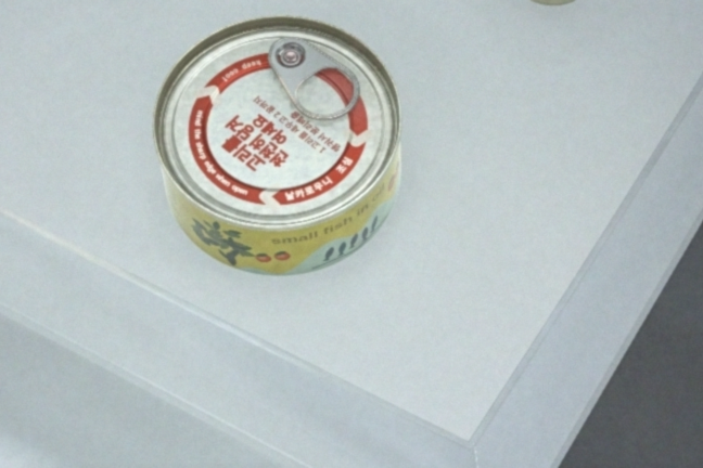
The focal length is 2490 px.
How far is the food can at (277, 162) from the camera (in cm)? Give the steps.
Actual size ~ 8.2 cm
Edge pixels: (277, 15), (277, 276)
Size in the image = 276 - 15 = 261 px
Depth = focal length * actual size / size in the image = 2490 * 8.2 / 261 = 78.2 cm
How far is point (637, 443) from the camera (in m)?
1.594
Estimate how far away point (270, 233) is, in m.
0.740
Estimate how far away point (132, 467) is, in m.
0.740
